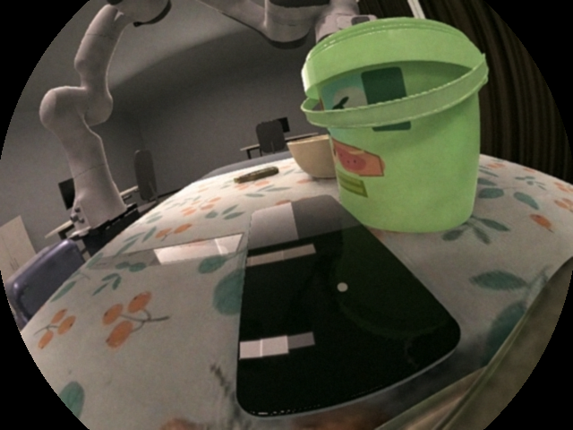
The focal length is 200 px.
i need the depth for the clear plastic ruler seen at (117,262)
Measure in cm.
about 14.9 centimetres
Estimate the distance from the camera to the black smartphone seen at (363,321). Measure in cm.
about 5.7 centimetres
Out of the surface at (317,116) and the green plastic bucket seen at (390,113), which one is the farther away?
the surface at (317,116)
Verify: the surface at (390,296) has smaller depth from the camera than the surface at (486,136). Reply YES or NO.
YES
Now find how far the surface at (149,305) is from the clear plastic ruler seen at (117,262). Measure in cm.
about 10.5 centimetres
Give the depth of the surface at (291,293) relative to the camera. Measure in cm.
about 7.8 centimetres
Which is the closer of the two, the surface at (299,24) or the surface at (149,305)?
the surface at (149,305)
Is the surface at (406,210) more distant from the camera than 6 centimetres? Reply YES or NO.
YES
